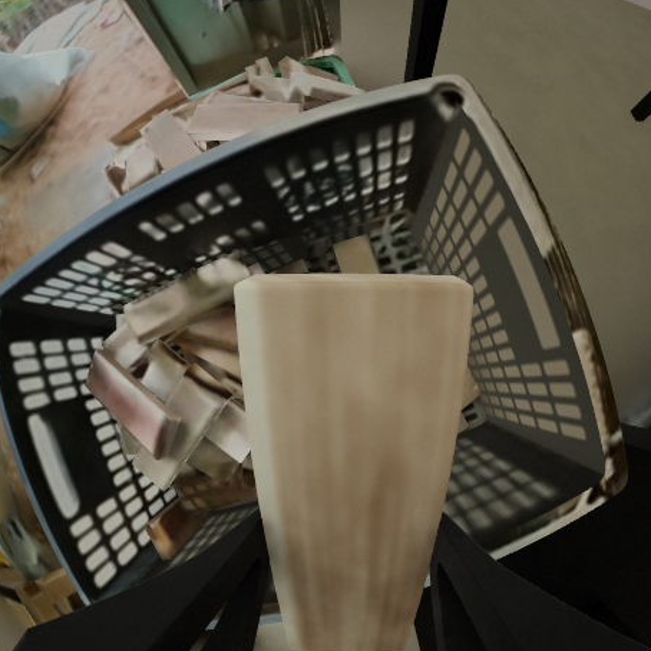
Q: Would you say the wood offcut at [330, 92] or the light wooden plank at [370, 385] is farther from the camera? Answer in a sentence.
A: The wood offcut is deeper.
Q: Estimate the camera's range to the point at [344, 621]. Tell me briefly.
A: Somewhere near 0.100 metres.
Q: More than 0.6 metres between the camera and the point at [227, 276]?
A: No.
Q: camera to the point at [121, 278] distance pls
Tell me briefly.
A: 0.336 metres or so.
Q: Camera-to-point at [132, 545] range? Tell me briefly.
A: Approximately 0.322 metres.
